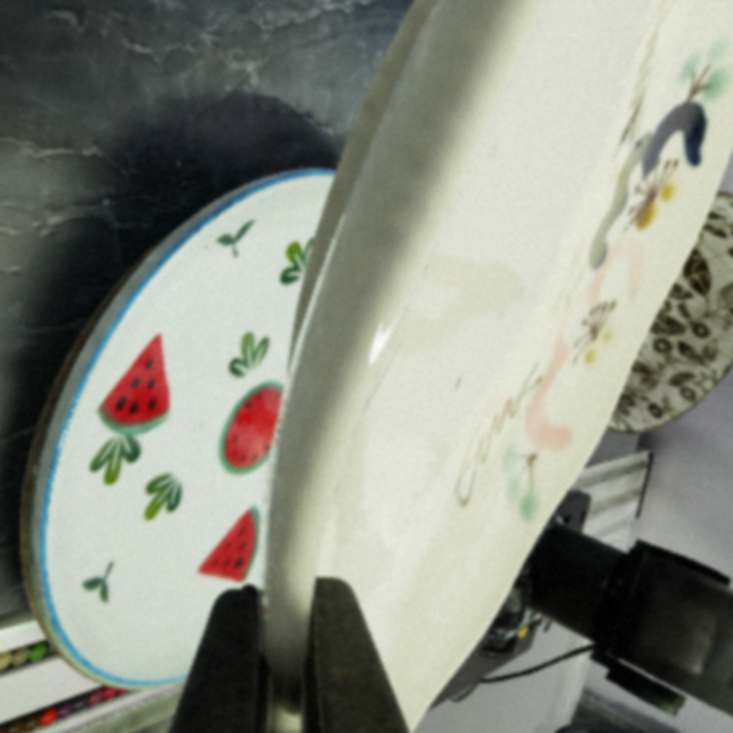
1. How far away does the point at (298, 440) sit from the point where this was shot, in cm?
Approx. 7.6 centimetres
2. Is the cream plate at (608, 36) less than 20 centimetres out from the lens? (yes/no)
Yes
3. Measured from the camera, is the point at (528, 454) farther than the point at (466, 378)? (yes/no)
Yes
4. Would you say the point at (568, 270) or the point at (64, 674) is farther from the camera?
The point at (64, 674)
